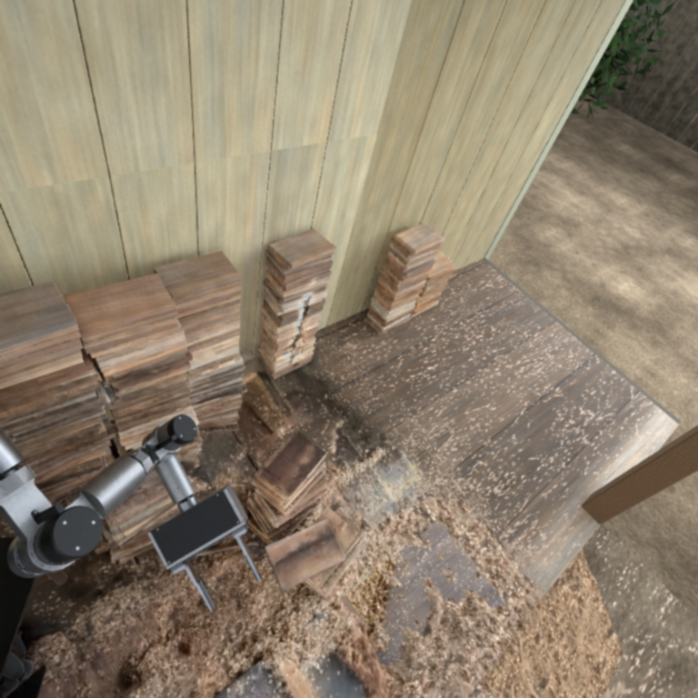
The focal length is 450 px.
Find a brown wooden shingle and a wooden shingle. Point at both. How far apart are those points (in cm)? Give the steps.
Brown wooden shingle: pixel (320, 541), depth: about 99.9 cm
Wooden shingle: pixel (114, 336), depth: about 73.2 cm
Offset across the image: about 55.3 cm
Depth offset = 99.9 - 73.2 = 26.7 cm
Straight-line distance = sqrt(offset across the image^2 + depth offset^2) = sqrt(55.3^2 + 26.7^2) = 61.4 cm
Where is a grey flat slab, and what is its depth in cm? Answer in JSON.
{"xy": [400, 613], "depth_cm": 104.4}
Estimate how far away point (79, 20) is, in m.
0.599
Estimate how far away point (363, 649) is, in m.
0.977
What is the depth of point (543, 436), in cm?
150.0
